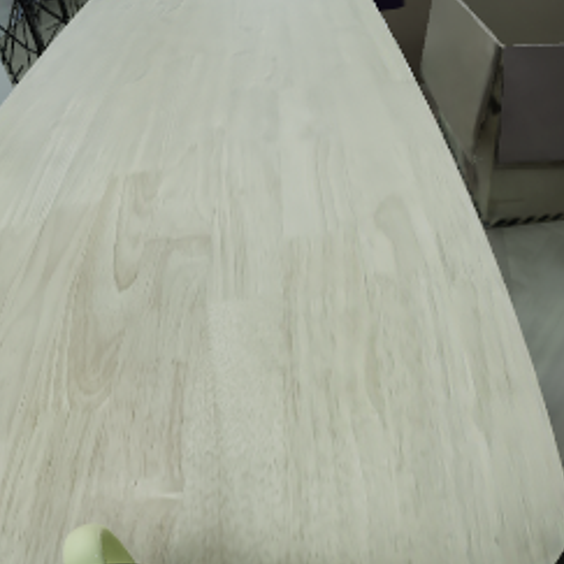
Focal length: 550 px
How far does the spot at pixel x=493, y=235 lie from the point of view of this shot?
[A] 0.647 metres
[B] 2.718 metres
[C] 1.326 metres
[C] 1.326 metres
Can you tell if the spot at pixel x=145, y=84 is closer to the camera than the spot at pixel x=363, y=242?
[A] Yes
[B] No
[B] No
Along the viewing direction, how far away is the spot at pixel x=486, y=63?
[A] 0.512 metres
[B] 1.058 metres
[B] 1.058 metres
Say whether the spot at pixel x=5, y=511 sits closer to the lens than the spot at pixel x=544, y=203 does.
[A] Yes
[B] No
[A] Yes
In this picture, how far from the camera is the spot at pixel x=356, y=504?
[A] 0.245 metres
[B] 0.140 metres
[A] 0.245 metres
